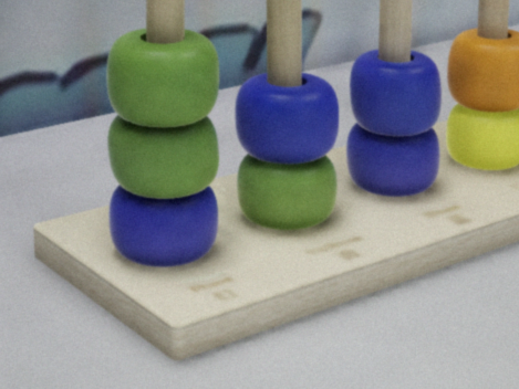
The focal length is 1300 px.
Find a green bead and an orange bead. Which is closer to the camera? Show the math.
Green bead: at (258, 185), depth ≈ 35.5 cm
Orange bead: at (501, 67), depth ≈ 39.8 cm
Comparison: 35.5 < 39.8
Closer: green bead
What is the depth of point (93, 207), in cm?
39.6
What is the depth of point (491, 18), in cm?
40.2
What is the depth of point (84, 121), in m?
0.470
